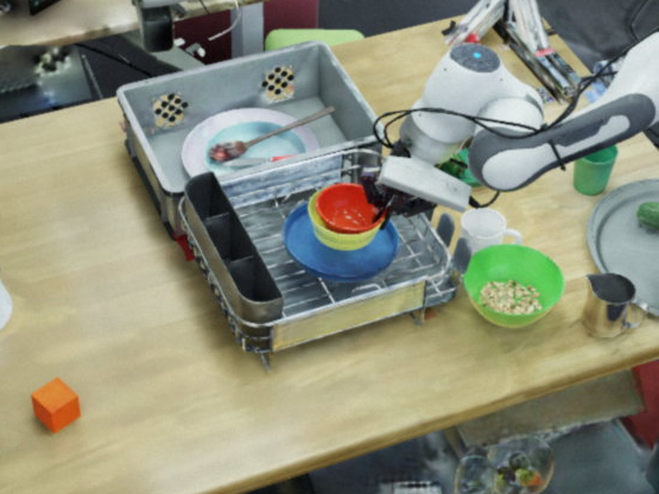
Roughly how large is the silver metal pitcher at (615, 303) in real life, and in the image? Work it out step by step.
Real span ≈ 10.0 cm
Edge pixels: (610, 337), (620, 274)
Span in pixels = √((620 - 610)² + (337 - 274)²) = 64 px
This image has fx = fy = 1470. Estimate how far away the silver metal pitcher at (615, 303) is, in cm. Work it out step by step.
Distance from the camera = focal length · real span / span in pixels = 1470 · 10.0 / 64 = 229.7 cm
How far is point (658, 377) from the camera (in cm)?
325.7
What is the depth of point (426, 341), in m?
2.320
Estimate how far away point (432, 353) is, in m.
2.303
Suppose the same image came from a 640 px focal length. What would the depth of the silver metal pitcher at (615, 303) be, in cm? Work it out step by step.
Distance from the camera = focal length · real span / span in pixels = 640 · 10.0 / 64 = 100.0 cm
